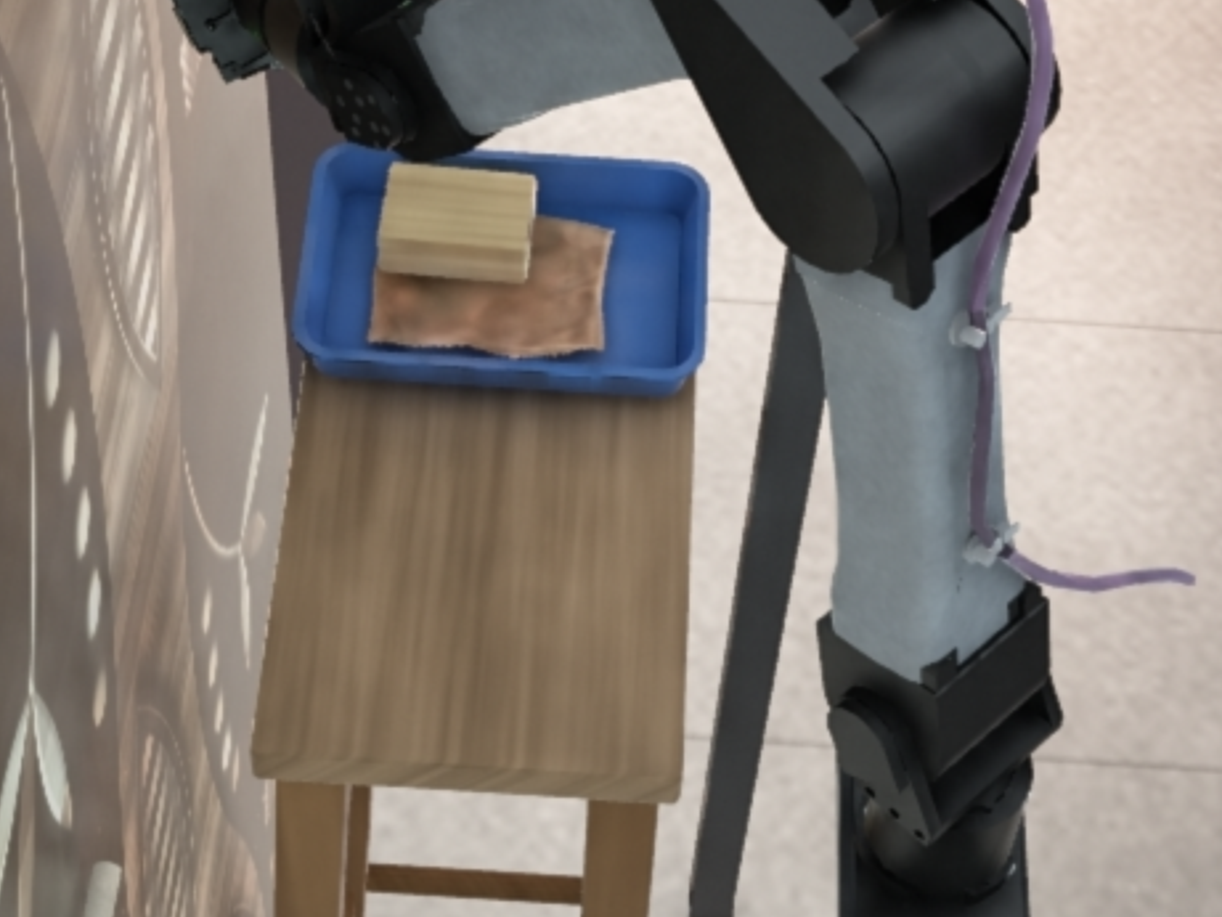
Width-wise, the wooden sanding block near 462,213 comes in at 0.1 metres.
